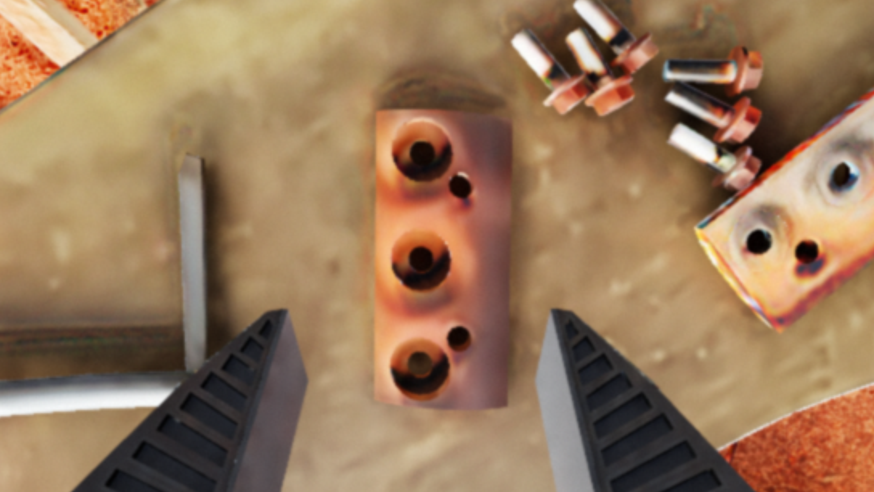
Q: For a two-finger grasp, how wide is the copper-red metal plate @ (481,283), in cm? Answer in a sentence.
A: From the image, the width of the copper-red metal plate @ (481,283) is estimated at 3.5cm.
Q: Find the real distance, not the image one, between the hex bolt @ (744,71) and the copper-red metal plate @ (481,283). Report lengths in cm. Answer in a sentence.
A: Taking depth into account, the hex bolt @ (744,71) and the copper-red metal plate @ (481,283) are 8.1cm apart.
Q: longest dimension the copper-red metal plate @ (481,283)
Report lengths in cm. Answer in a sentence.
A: The estimated length of the copper-red metal plate @ (481,283) is 7.5cm.
